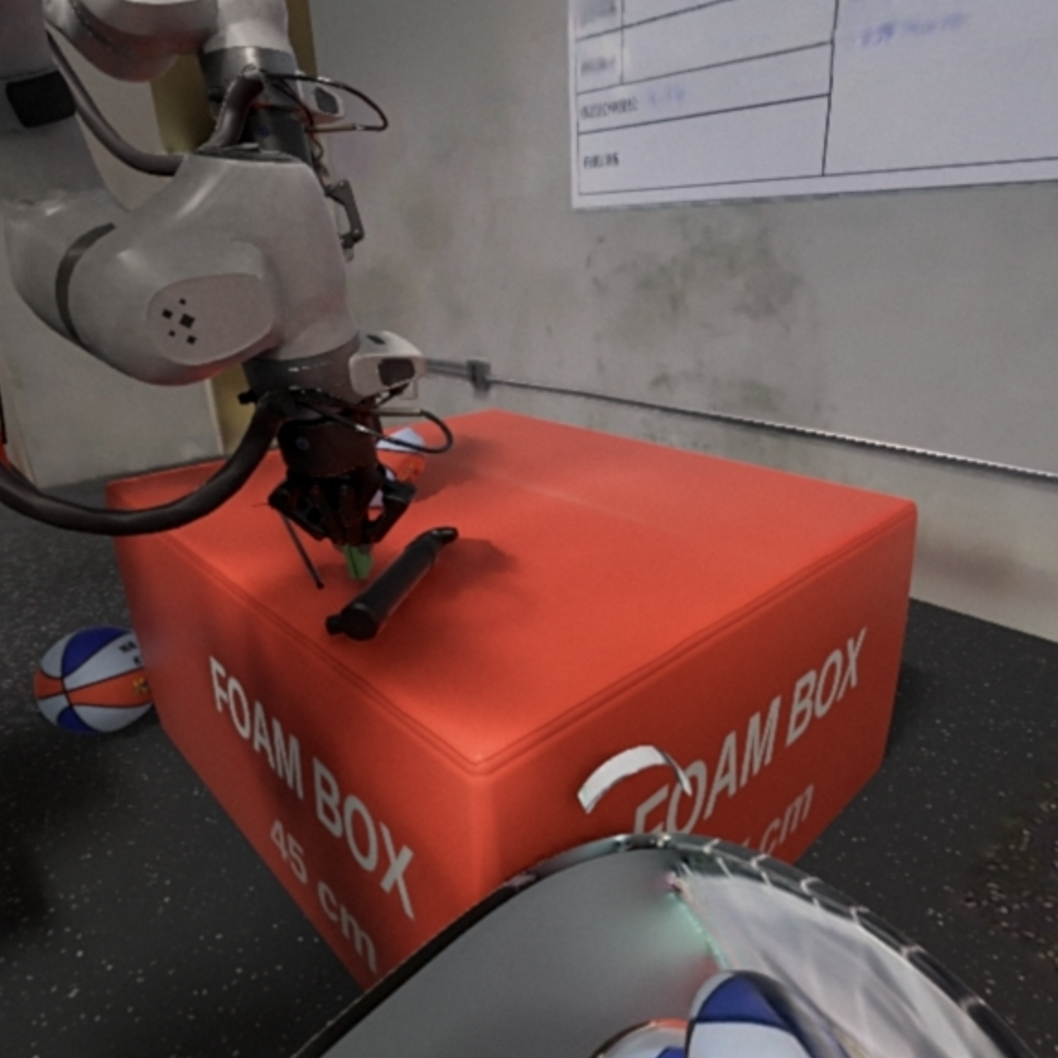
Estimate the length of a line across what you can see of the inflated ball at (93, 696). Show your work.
Actual span: about 16.8 cm
Edges: (76, 632), (104, 733)
Span in the image = sqrt((104 - 76)^2 + (733 - 632)^2) = 105 px
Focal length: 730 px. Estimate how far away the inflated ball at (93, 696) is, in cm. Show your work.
Depth = focal length * actual span / span in the image = 730 * 16.8 / 105 = 116.8 cm
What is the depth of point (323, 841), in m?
0.735
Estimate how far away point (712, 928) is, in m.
0.510
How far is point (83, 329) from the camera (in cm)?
42.4
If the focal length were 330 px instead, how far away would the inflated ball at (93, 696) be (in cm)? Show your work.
Depth = focal length * actual span / span in the image = 330 * 16.8 / 105 = 52.8 cm
